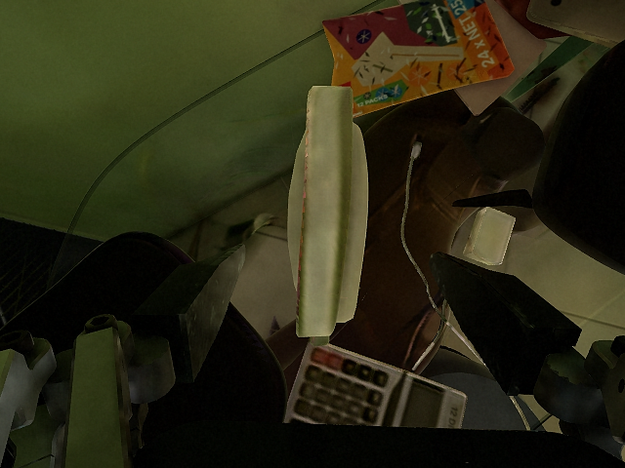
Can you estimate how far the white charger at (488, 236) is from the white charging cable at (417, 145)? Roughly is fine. 5 in
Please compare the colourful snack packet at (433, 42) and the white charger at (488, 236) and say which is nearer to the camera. the white charger
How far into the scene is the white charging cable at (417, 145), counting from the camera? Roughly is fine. 15 in
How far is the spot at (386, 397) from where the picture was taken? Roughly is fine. 13 in
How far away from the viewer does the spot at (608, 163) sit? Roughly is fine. 12 in
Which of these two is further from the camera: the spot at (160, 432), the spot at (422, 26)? the spot at (422, 26)
